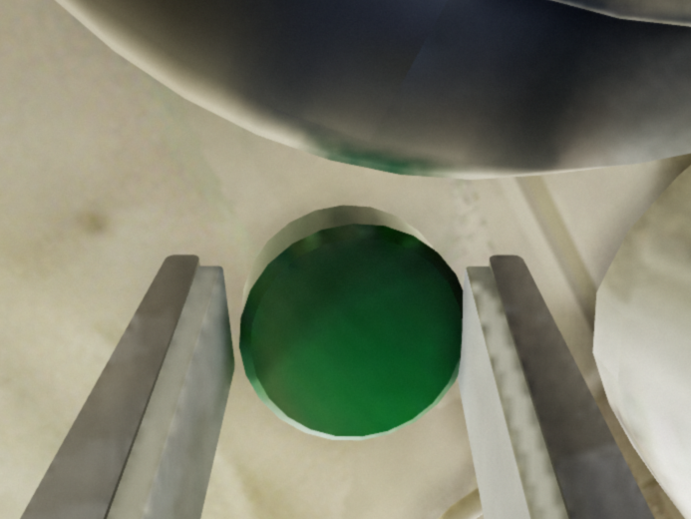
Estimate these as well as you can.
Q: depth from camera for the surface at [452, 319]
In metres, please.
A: about 0.089 metres
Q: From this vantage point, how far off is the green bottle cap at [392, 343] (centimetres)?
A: about 8.9 centimetres
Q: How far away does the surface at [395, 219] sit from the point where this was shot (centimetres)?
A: about 9.4 centimetres
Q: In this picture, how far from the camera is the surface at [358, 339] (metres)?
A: about 0.088 metres
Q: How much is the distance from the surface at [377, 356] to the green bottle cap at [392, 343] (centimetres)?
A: about 0.3 centimetres
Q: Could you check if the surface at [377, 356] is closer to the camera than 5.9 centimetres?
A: nope
